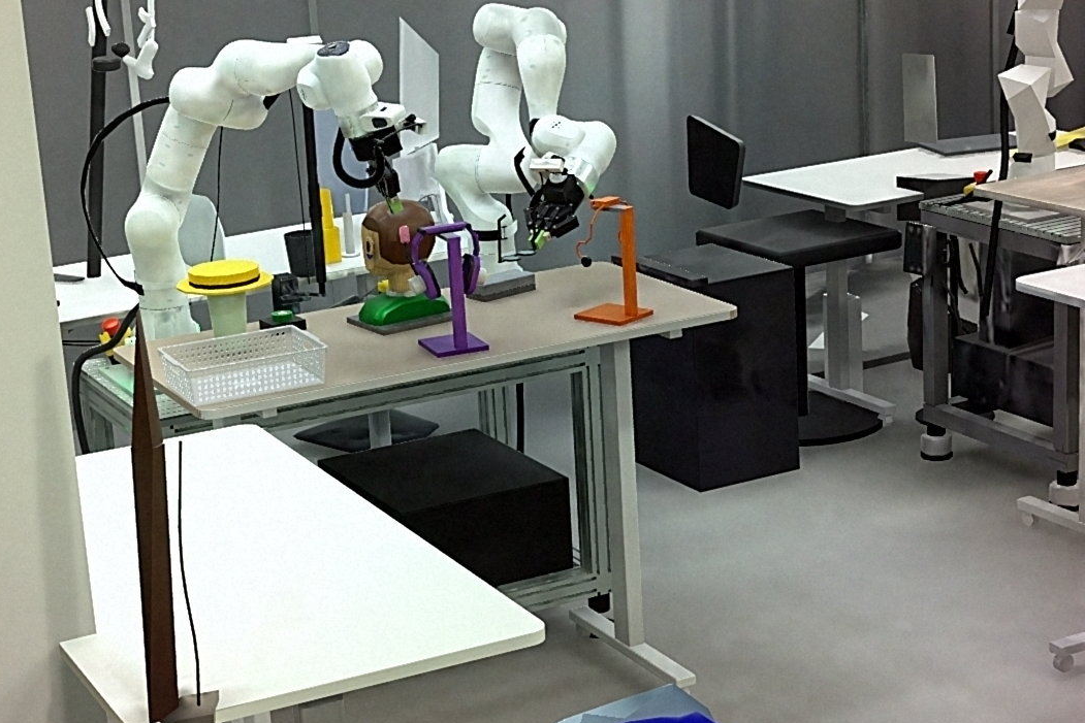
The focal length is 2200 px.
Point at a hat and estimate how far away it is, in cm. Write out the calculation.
Location: (208, 281)
Edges: (184, 279), (270, 274)
Size in the image = sqrt((270 - 184)^2 + (279 - 274)^2) = 86 px
Real size: about 18.3 cm
Distance from the camera = focal length * real size / size in the image = 2200 * 18.3 / 86 = 468.1 cm
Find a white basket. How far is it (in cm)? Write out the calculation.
Location: (197, 389)
Edges: (166, 378), (327, 351)
Size in the image = sqrt((327 - 166)^2 + (378 - 351)^2) = 163 px
Real size: about 32.7 cm
Distance from the camera = focal length * real size / size in the image = 2200 * 32.7 / 163 = 441.3 cm
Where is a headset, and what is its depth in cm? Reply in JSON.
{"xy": [470, 275], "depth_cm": 443.0}
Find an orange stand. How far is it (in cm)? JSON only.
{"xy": [619, 316], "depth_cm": 458.6}
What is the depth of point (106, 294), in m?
5.412
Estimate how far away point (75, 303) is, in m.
5.340
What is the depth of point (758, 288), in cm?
616.1
